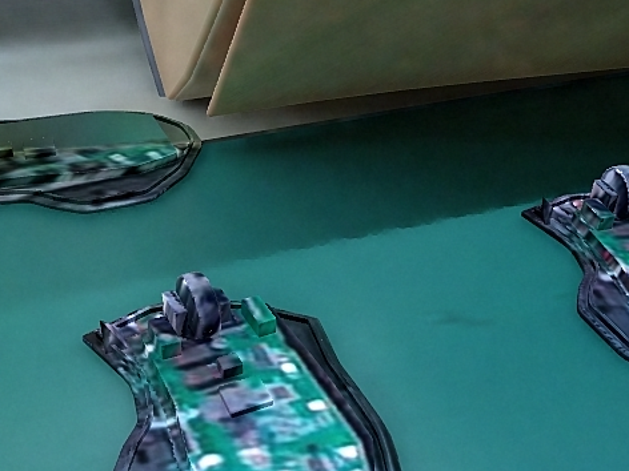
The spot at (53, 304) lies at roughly 297 millimeters from the camera.
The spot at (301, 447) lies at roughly 244 millimeters from the camera.
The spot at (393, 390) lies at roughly 273 millimeters from the camera.
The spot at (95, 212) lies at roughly 338 millimeters from the camera.
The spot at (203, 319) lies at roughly 272 millimeters from the camera.
